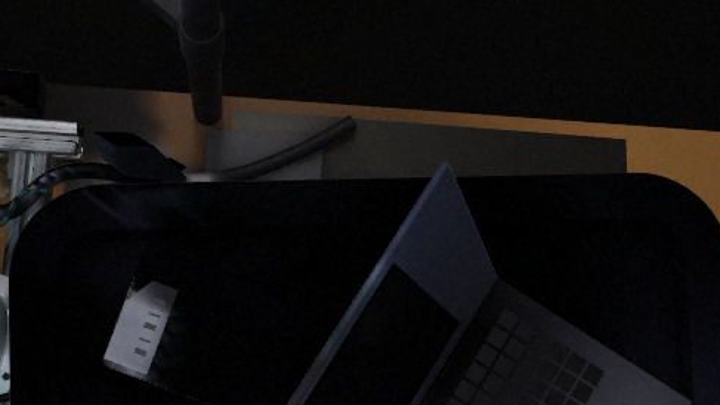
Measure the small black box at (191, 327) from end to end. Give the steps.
True size: about 15.4 cm
Endpoints: (122, 302), (292, 364)
Size in pixels = sqrt((292 - 122)^2 + (364 - 302)^2) = 181 px
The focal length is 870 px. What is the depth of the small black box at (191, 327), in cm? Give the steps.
Depth = focal length * true size / size in pixels = 870 * 15.4 / 181 = 74.0 cm
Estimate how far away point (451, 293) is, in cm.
72.4
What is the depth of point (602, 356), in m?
0.788
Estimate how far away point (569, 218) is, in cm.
79.3
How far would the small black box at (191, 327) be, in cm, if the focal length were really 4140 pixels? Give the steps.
Depth = focal length * true size / size in pixels = 4140 * 15.4 / 181 = 352.2 cm
